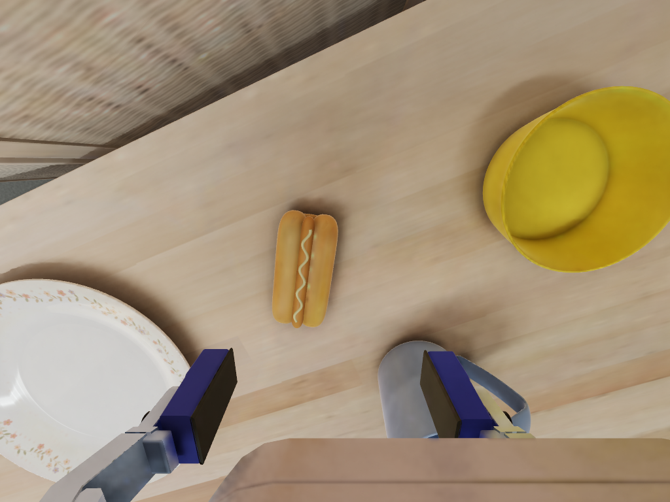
Say the depth of the yellow container located at (537, 181). Answer in cm.

22.9

Which is farther away in this picture, the spot at (137, 487) or the toy hot dog located at (304, 296)?

toy hot dog located at (304, 296)

Which of the two, the spot at (623, 241) or the spot at (25, 315), is further from the camera?

spot at (25, 315)

Report the depth value at the spot at (634, 158). Answer in cm.

20.6

What distance separates the spot at (69, 340) from the yellow container located at (537, 181), in cm?

45.9

From the camera's point of view, is the spot at (575, 245) or the spot at (69, 340) farther away?

spot at (69, 340)

